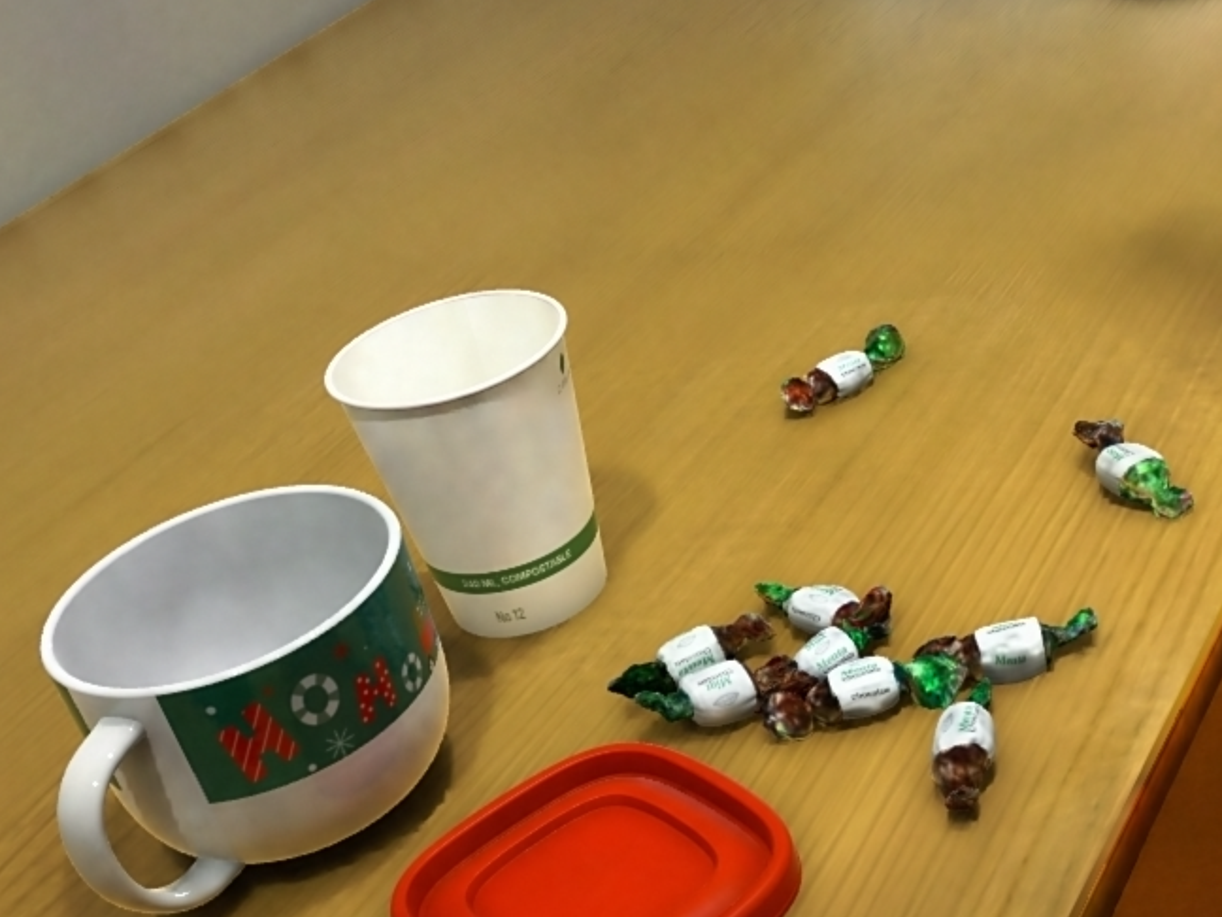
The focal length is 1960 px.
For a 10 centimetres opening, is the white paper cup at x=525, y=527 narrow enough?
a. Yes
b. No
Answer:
a.
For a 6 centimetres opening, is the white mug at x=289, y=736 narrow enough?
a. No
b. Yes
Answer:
a.
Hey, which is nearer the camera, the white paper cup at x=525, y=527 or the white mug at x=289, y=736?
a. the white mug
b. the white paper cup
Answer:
a.
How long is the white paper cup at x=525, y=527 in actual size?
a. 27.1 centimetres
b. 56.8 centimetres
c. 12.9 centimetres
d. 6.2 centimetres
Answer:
c.
